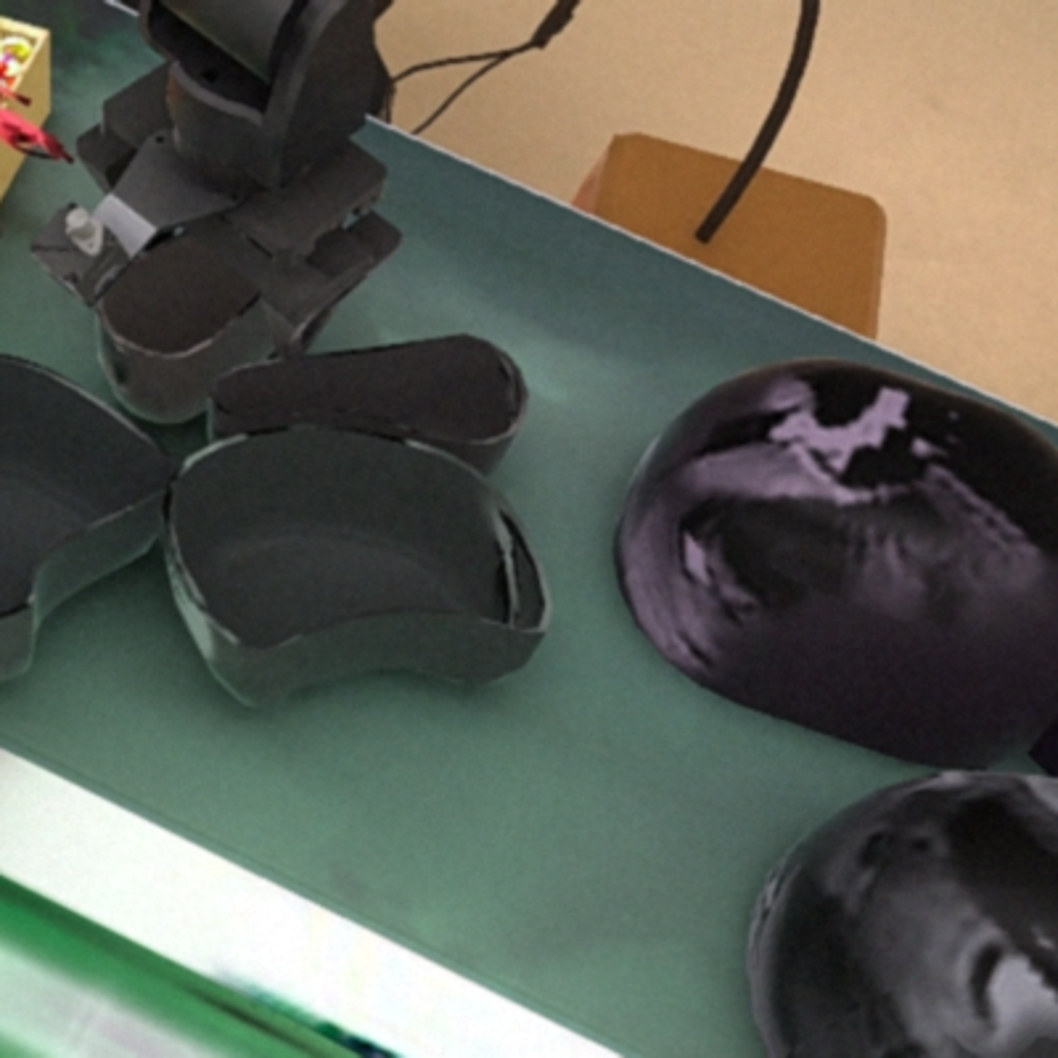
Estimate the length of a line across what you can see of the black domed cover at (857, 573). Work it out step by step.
True size ≈ 15.5 cm
Opposite edges: (806, 728), (922, 381)
Apparent size = sqrt((922 - 806)^2 + (728 - 381)^2) = 366 px
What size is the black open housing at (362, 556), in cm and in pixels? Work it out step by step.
True size ≈ 14.9 cm
Opposite edges: (169, 575), (531, 541)
Apparent size = sqrt((531 - 169)^2 + (575 - 541)^2) = 364 px
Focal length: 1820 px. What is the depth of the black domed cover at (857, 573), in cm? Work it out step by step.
Depth = focal length * true size / apparent size = 1820 * 15.5 / 366 = 77.1 cm
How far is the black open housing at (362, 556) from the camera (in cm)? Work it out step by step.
Depth = focal length * true size / apparent size = 1820 * 14.9 / 364 = 74.5 cm
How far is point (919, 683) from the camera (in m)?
0.747
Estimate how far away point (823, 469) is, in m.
0.741
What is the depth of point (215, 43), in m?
0.684
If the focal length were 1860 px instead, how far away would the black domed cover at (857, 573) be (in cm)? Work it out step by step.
Depth = focal length * true size / apparent size = 1860 * 15.5 / 366 = 78.8 cm
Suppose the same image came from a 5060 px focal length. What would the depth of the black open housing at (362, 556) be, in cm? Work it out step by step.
Depth = focal length * true size / apparent size = 5060 * 14.9 / 364 = 207.1 cm
